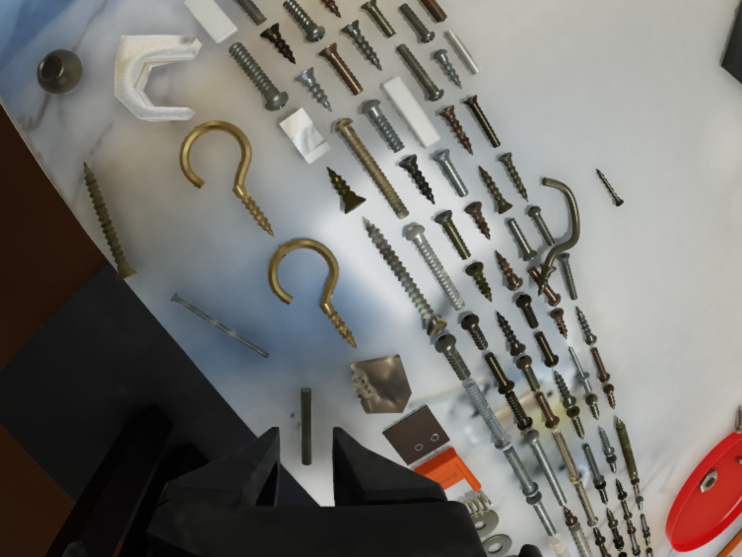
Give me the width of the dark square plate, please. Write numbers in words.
twenty-two millimetres
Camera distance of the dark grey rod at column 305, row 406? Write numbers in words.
one hundred seventy-four millimetres
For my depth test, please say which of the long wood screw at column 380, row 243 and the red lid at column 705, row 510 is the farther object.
the red lid
